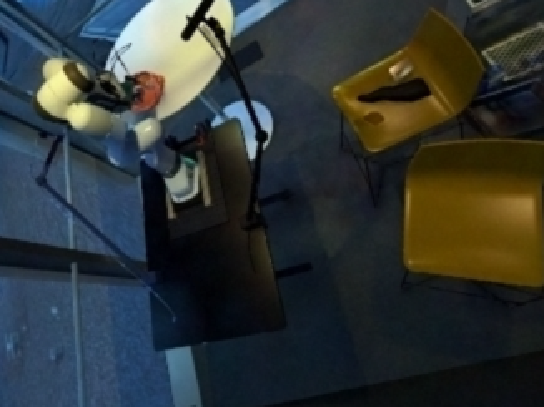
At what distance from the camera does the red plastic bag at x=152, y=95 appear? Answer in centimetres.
169 cm

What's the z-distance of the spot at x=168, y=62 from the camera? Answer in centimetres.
171 cm

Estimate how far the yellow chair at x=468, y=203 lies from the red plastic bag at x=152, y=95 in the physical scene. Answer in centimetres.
153 cm

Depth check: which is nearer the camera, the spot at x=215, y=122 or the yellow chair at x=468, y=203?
The yellow chair at x=468, y=203

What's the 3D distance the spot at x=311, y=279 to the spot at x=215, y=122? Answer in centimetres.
154 cm

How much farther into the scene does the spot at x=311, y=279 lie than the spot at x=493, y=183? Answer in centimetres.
82 cm

